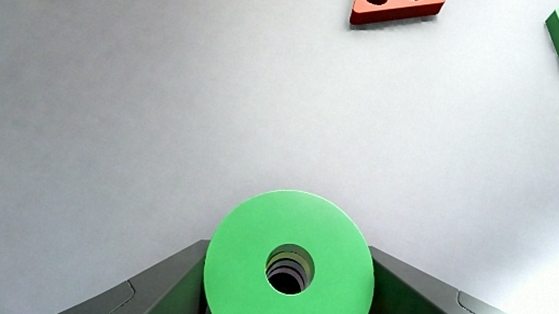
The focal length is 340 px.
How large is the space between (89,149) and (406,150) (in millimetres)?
132

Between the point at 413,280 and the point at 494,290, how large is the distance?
0.067 metres

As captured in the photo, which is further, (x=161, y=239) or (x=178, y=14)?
(x=178, y=14)

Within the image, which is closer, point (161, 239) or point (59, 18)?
point (161, 239)

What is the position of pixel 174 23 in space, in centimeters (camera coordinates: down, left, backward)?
(-6.8, 5.4, -17.6)

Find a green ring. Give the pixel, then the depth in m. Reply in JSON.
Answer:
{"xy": [337, 303], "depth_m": 0.085}

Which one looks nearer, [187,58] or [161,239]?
[161,239]

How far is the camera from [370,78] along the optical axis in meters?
0.166

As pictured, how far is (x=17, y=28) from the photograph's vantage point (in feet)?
0.551

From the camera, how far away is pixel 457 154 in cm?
14.8

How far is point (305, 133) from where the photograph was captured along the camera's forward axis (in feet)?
0.487

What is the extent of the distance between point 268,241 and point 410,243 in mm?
65

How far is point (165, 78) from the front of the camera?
6.24 inches

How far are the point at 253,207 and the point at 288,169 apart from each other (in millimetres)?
46

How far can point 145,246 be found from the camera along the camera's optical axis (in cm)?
12.2

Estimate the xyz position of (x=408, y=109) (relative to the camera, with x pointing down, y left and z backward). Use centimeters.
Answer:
(-2.2, -5.9, -15.8)

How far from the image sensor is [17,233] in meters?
0.122

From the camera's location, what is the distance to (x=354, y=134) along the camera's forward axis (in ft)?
0.491
